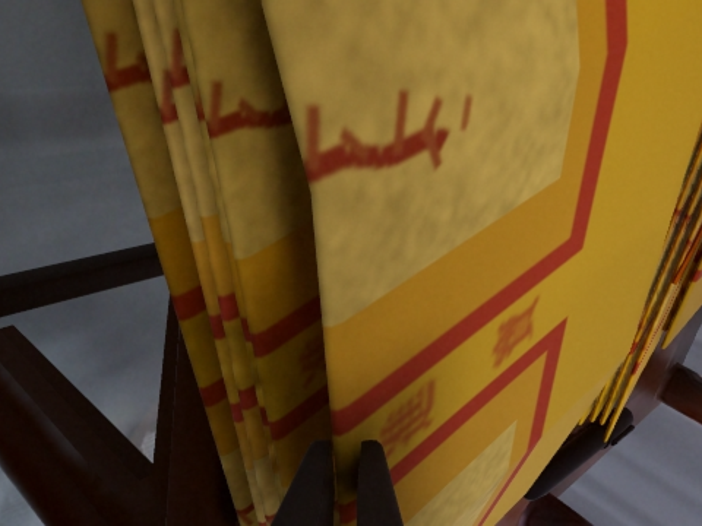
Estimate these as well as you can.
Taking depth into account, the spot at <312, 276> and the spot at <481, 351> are 37 mm apart.
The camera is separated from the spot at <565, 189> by 130 mm.
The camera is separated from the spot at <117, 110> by 111 mm.
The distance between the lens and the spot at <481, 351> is 138 mm.
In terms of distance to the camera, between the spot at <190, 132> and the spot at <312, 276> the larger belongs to the spot at <312, 276>.
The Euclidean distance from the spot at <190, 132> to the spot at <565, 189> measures 68 mm.
